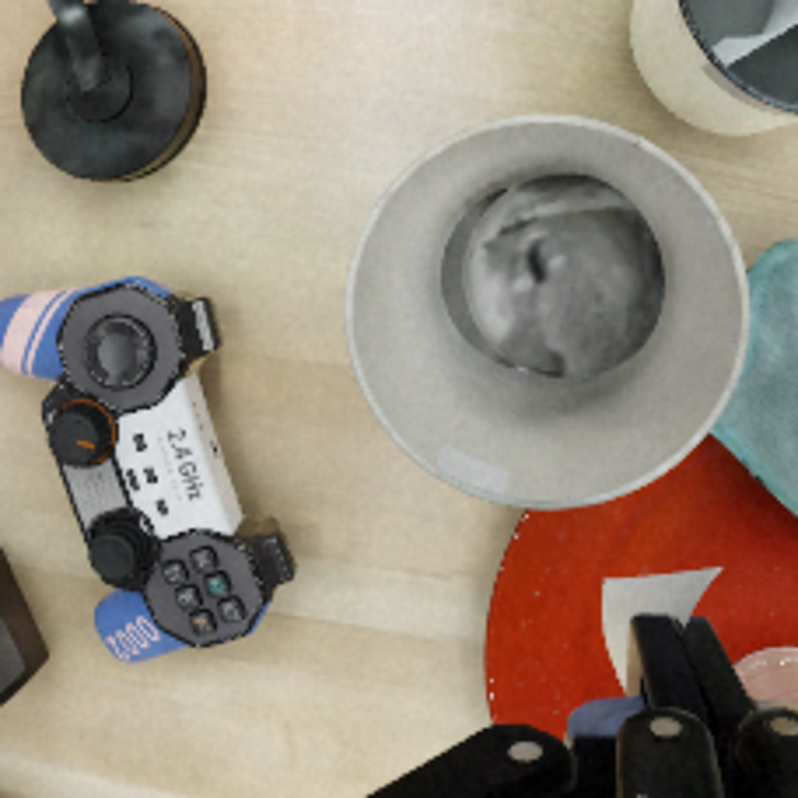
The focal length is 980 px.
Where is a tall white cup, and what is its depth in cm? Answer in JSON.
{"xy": [439, 344], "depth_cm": 32.6}
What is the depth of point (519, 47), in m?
0.310
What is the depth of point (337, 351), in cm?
35.6
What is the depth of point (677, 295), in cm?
28.6
